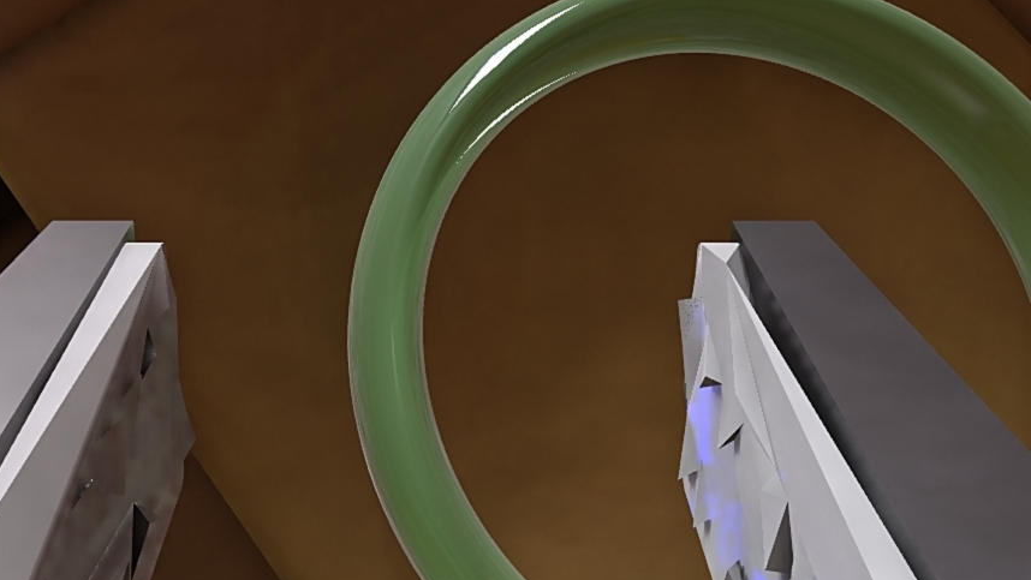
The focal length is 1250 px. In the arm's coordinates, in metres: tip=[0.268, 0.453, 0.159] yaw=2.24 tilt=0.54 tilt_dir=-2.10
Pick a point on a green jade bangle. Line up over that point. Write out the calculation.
Green jade bangle: at (474, 99)
Going straight down, the gripper lands at: (563, 359)
Offset right in the picture ≈ -0.006 m
Offset up in the picture ≈ 0.024 m
Picture right, in the arm's axes = (cos(yaw), sin(yaw)) = (cos(2.24), sin(2.24)) = (-0.620, 0.784)
Picture up, in the arm's axes = (-sin(yaw), cos(yaw)) = (-0.784, -0.620)
Move = offset right × picture right + offset up × picture up = -0.006 × (-0.620, 0.784) + 0.024 × (-0.784, -0.620) = (-0.015, -0.020) m
Goal = tip + move = (0.268, 0.453) + (-0.015, -0.020) = (0.253, 0.433) m
Distance to move = √((-0.015)² + (-0.020)²) = 0.025 m
Lined up before the move (within 0.02 m)? 0.025 ≥ 0.02, so no
